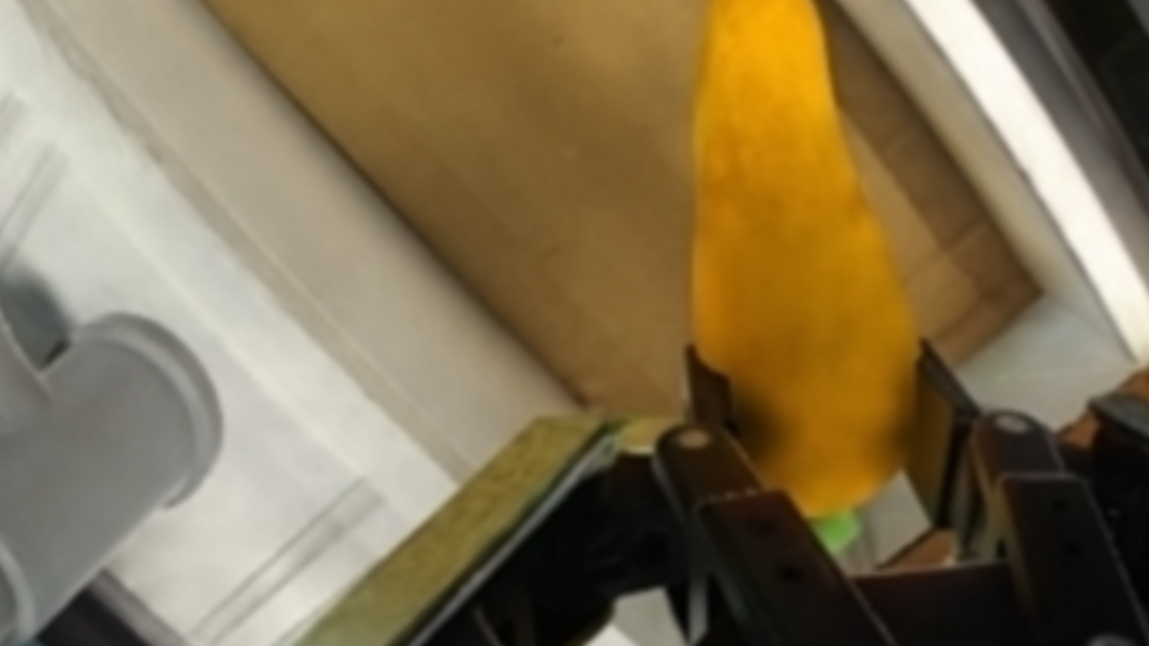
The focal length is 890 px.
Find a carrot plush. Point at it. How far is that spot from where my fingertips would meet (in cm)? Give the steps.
Where the fingertips would meet: at (804, 381), depth ≈ 17.3 cm
Carrot plush: at (782, 167), depth ≈ 14.5 cm
Ahead = object depth - fingertip depth = 14.5 - 17.3 = -2.8 cm
Right of the fingertips ≈ -0.8 cm
Down from the fingertips ≈ -3.7 cm
Total distance = sqrt(ahead^2 + right^2 + down^2) = sqrt((-2.8)^2 + (-0.8)^2 + (-3.7)^2) = 4.7 cm
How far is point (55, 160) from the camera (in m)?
0.172
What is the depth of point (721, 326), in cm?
15.2
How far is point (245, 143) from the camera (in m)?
0.225
